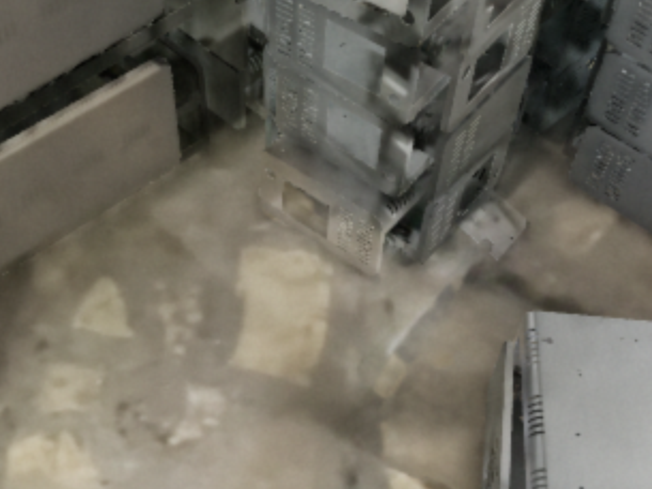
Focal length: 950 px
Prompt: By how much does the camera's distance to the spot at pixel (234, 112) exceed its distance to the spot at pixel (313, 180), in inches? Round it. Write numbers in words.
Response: seven inches

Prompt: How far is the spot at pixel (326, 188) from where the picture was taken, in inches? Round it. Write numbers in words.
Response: forty-five inches

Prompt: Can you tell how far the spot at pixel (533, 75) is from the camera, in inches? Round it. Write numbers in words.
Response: fifty inches

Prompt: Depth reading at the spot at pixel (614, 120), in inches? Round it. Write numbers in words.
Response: forty-seven inches

